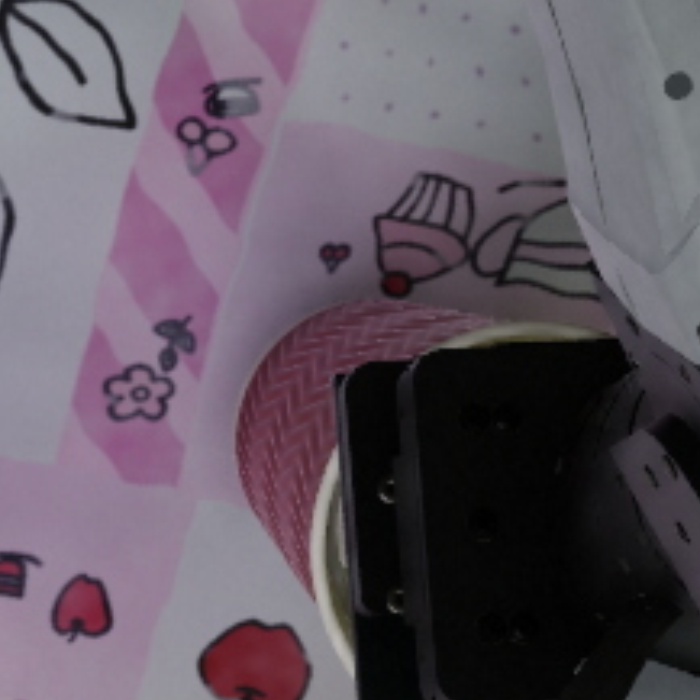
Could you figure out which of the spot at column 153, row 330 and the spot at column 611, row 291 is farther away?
The spot at column 153, row 330
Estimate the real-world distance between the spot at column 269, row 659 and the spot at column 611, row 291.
0.41 m
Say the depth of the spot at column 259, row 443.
1.23 m
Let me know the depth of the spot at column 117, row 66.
1.24 m
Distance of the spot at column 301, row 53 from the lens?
1.25 m
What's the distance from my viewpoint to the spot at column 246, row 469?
1.25 m
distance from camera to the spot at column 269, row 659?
1.29 m
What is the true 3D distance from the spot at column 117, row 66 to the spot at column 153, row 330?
0.06 m
